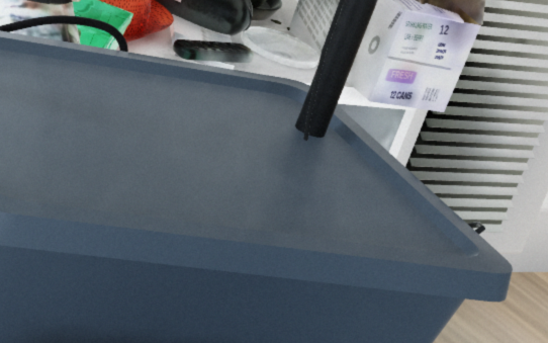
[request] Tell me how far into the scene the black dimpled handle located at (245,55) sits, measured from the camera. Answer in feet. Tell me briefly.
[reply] About 10.7 feet.
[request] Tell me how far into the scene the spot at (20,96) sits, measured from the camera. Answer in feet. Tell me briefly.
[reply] About 6.7 feet.
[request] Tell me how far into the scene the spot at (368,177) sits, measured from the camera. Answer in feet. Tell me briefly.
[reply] About 7.1 feet.
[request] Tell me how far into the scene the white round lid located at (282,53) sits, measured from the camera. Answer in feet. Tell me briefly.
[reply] About 11.1 feet.
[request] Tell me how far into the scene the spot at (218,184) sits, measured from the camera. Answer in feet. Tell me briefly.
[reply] About 6.6 feet.
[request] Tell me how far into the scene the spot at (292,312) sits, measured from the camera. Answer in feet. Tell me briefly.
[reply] About 6.5 feet.
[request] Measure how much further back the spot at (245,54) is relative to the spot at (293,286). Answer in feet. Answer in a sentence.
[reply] The gap is 4.3 feet.
